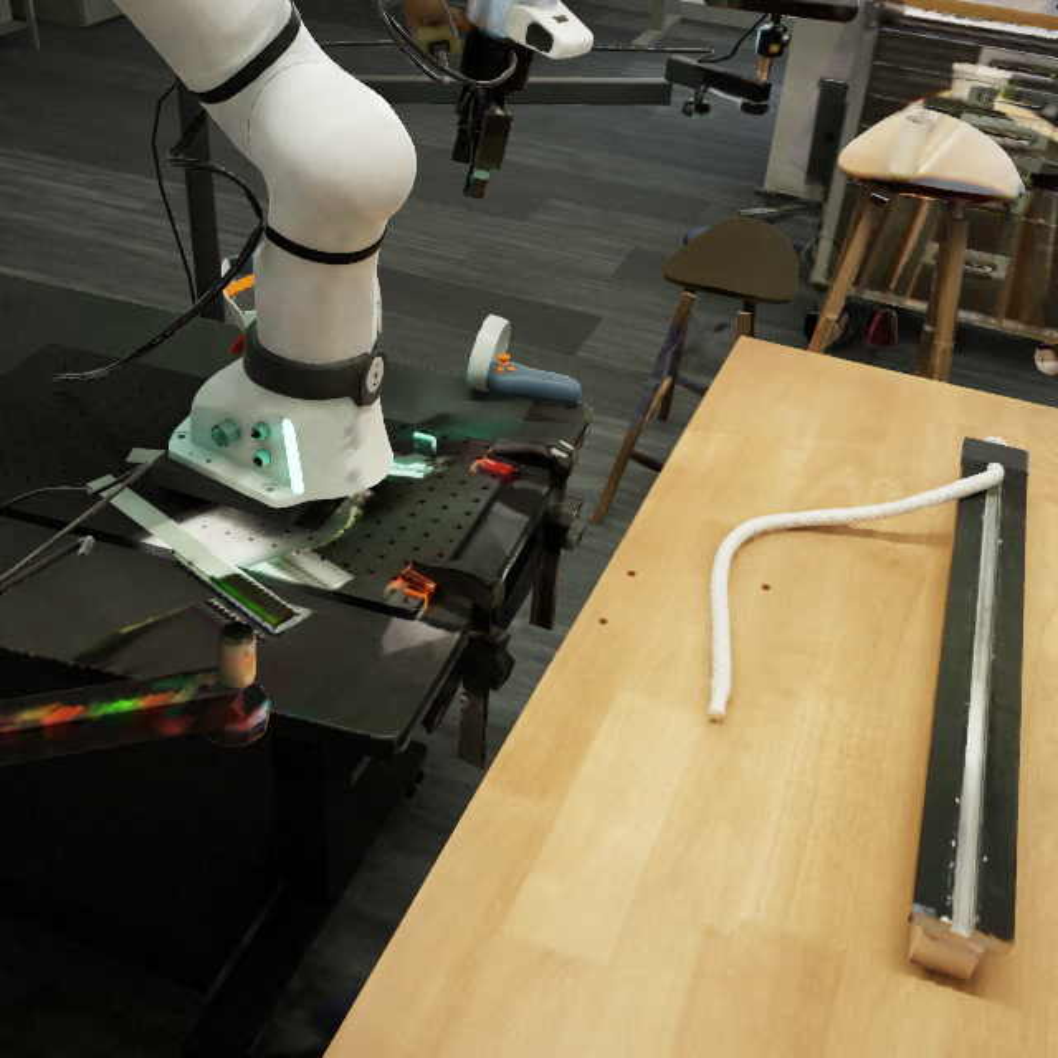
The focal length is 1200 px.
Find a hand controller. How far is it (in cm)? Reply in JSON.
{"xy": [508, 381], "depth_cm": 142.6}
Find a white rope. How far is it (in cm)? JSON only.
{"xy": [749, 528], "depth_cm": 123.4}
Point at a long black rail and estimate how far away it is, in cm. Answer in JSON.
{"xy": [976, 635], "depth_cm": 106.8}
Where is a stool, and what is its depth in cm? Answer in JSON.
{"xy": [748, 266], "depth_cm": 242.1}
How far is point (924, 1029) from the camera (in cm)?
80.7
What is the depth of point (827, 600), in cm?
117.0
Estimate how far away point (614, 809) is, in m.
0.942
